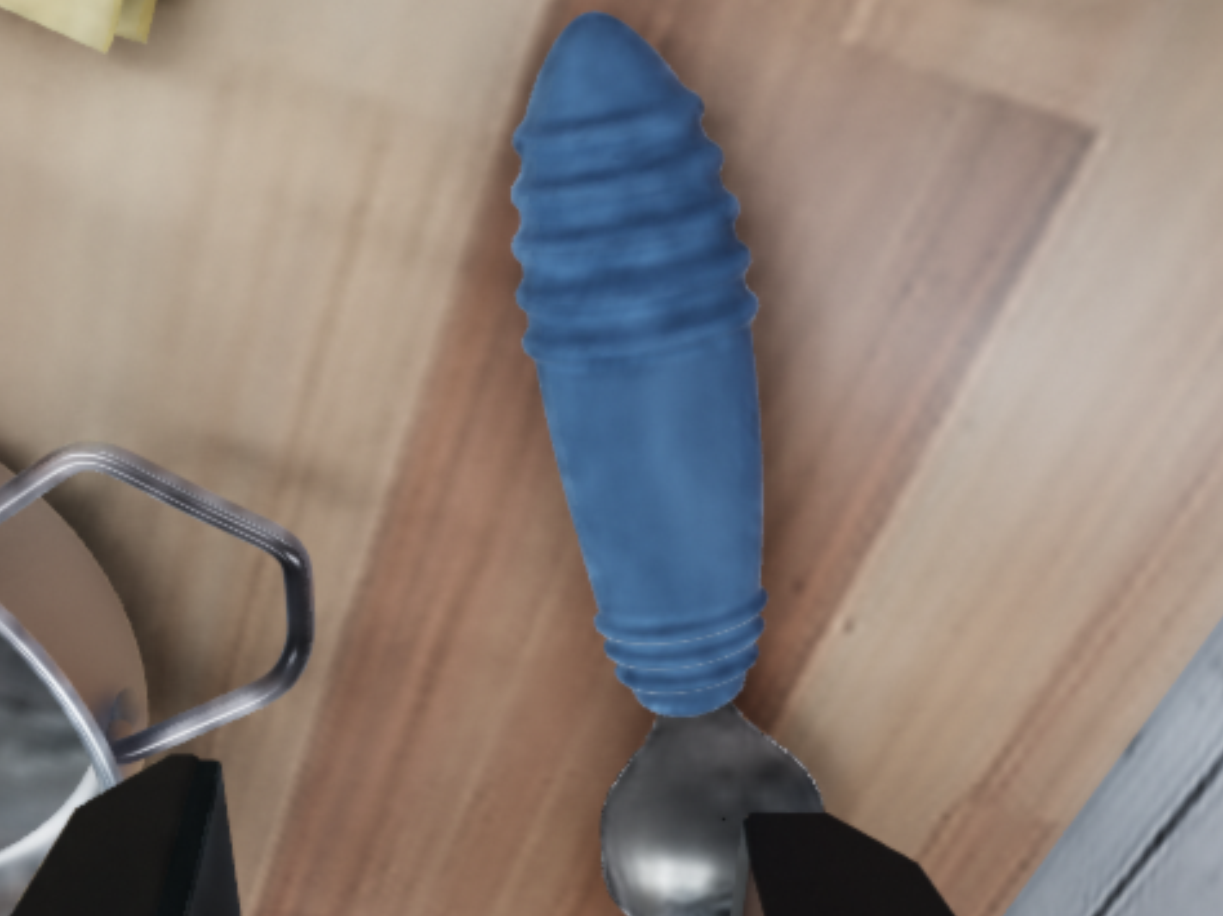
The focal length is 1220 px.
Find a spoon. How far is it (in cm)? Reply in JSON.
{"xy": [615, 316], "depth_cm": 12.0}
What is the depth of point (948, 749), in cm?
16.8
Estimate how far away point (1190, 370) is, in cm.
14.2
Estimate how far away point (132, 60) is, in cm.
12.3
